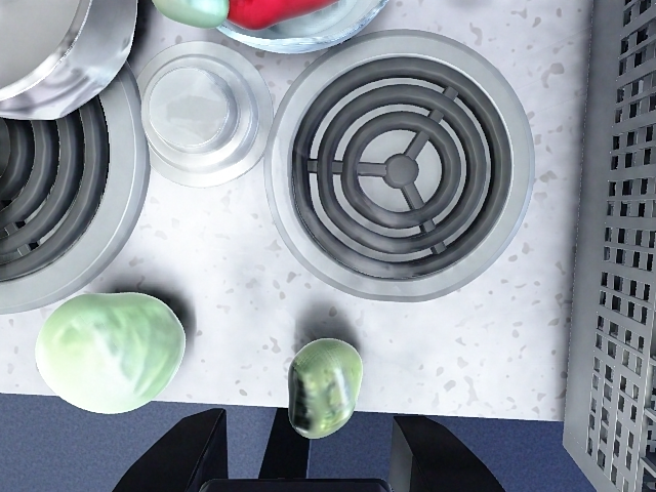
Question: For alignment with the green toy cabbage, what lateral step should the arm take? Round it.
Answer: Left 3 inches

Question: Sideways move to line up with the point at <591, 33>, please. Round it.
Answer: Right 5 inches

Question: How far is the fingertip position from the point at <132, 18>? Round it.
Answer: ~7 inches

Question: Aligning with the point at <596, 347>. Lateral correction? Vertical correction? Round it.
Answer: Right 5 inches, up 1 inch

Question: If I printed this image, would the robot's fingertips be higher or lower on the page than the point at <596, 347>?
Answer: Lower

